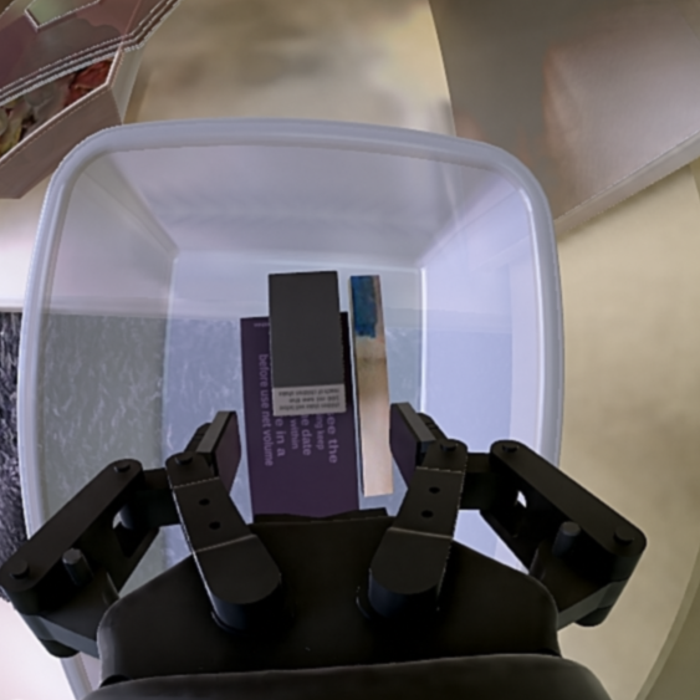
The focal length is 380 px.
The spot at pixel column 667, row 451 is how far from the camera in centimetres?
11.2 centimeters
From the camera, how far is the small grey box near column 317, row 376 in centimetres?
18.8 centimeters
Find the distance between the long thin wooden block near column 377, row 458 and the camera. Report lengths in centimetres.
21.7 centimeters
i need the depth for the lid near column 88, row 21
Report lengths in centimetres.
14.5 centimeters
Camera-to-spot at pixel column 648, row 521 range in centimetres?
11.4 centimeters
What distance is the spot at pixel column 100, row 65 from the camera at in centimetres?
18.9 centimeters
Need depth of the spot at pixel column 57, row 522 from the camera. Report lengths in centimetres.
6.3 centimeters
How far is the spot at pixel column 556, row 548 from where the picture was taken in centimetres?
6.8 centimeters
